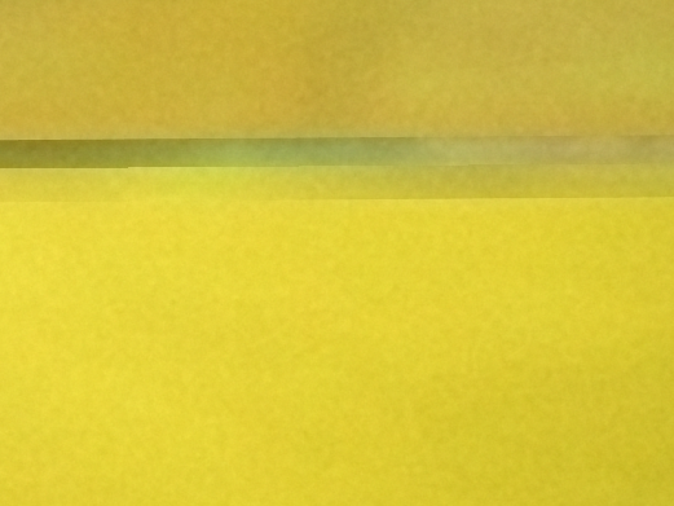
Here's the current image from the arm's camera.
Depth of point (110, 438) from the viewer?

6.7 centimetres.

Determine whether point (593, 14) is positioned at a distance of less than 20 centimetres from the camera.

Yes.

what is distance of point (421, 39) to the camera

6.8 centimetres.

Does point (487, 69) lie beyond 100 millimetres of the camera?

No.

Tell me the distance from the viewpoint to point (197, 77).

6.4 centimetres.

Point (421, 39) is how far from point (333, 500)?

1.9 centimetres.

